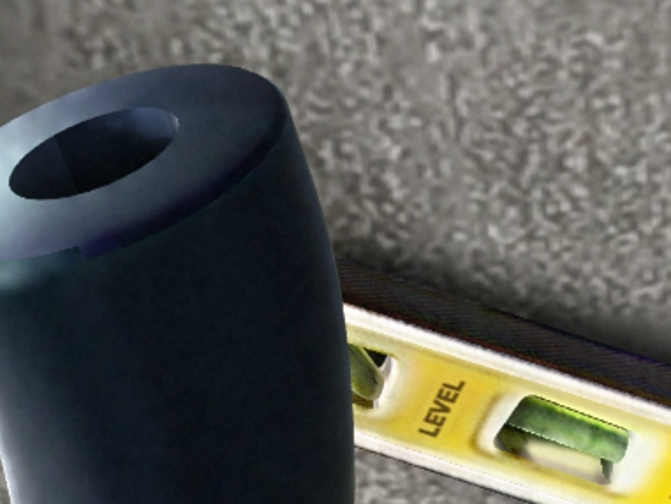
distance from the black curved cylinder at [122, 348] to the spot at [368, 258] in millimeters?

188 mm

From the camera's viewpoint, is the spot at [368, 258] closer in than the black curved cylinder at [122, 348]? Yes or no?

No

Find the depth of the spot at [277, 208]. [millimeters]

97 mm

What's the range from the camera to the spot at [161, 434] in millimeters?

98 mm

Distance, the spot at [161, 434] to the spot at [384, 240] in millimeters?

180 mm

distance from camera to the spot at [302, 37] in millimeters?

246 mm

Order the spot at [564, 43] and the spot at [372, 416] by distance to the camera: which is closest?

The spot at [564, 43]

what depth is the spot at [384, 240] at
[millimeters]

275 mm

